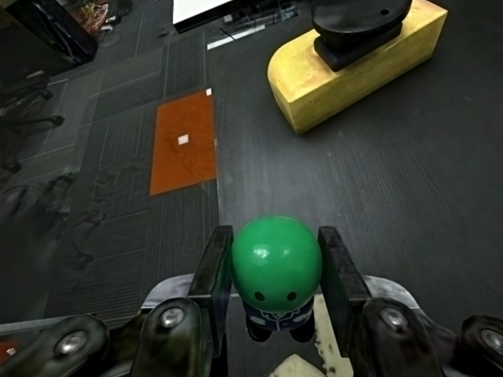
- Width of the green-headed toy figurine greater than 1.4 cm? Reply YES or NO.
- YES
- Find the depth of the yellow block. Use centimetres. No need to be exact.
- ~16 cm
